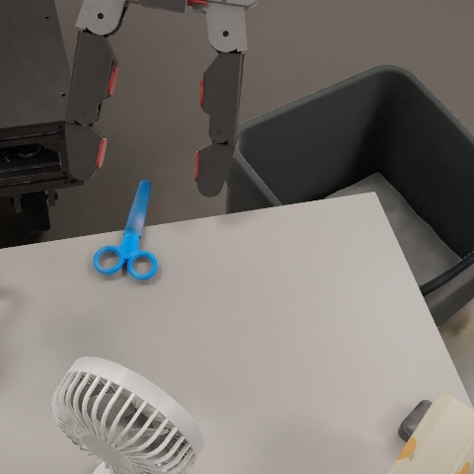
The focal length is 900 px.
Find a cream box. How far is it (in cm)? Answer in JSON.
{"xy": [451, 430], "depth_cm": 69.3}
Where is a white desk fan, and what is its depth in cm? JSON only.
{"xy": [142, 434], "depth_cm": 58.5}
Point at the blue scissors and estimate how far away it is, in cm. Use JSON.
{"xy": [135, 232], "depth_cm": 89.8}
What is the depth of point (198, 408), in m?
0.807
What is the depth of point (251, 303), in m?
0.876
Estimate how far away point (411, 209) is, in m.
1.486
